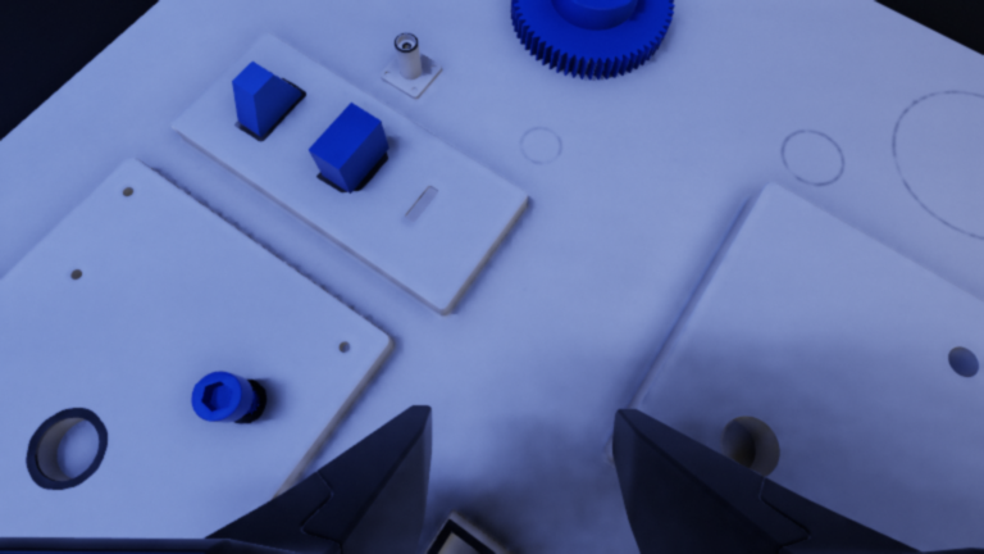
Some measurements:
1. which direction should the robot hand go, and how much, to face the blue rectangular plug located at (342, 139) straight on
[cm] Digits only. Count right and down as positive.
-5.2, -6.0
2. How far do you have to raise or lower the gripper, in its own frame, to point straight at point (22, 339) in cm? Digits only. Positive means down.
-0.2
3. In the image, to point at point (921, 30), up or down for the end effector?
up
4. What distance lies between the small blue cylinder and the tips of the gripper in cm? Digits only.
8.7
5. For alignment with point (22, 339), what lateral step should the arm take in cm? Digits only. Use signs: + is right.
-14.6
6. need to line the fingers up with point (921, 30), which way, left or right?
right
